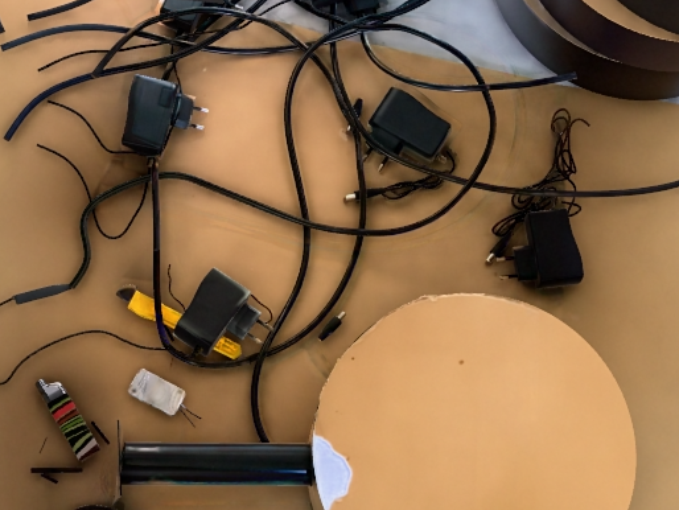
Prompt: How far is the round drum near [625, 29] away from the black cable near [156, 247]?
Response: 0.50 metres

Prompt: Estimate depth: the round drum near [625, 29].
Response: 1.92 metres

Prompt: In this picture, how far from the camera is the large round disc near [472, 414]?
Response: 1.87 metres

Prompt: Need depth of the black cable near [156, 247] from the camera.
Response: 1.94 metres

